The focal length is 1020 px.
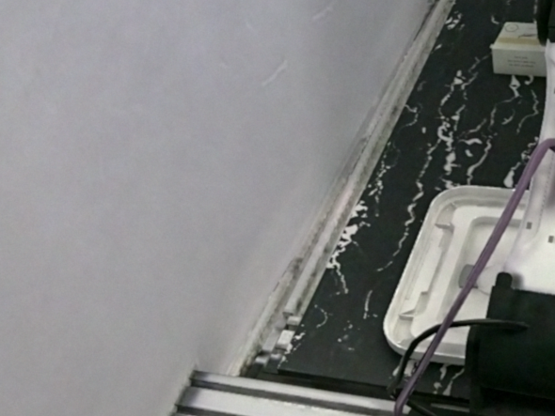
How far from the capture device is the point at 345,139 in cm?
117.0

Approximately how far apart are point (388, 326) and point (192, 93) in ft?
0.848

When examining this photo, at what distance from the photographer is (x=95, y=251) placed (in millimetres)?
760

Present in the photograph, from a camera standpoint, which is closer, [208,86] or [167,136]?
[167,136]

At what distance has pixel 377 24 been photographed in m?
1.237

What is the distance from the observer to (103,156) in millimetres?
762

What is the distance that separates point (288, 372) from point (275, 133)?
25.5 centimetres

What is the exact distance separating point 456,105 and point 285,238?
0.816ft

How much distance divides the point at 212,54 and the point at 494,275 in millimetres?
316

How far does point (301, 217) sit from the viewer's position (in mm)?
1086

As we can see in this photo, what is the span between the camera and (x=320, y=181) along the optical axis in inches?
44.06

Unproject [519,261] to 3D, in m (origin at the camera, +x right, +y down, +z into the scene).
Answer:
(0.166, 0.036, 0.688)

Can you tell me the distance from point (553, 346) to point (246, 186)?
39.9 cm

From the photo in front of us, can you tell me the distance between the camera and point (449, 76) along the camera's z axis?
1.176 metres

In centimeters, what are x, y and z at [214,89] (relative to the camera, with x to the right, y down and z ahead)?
(-5.4, -10.2, 91.0)

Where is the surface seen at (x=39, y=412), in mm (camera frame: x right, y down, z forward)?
(-163, 141, 708)

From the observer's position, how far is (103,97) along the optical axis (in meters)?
0.758

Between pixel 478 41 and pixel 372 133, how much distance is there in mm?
176

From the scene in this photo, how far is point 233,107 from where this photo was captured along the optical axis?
37.19 inches
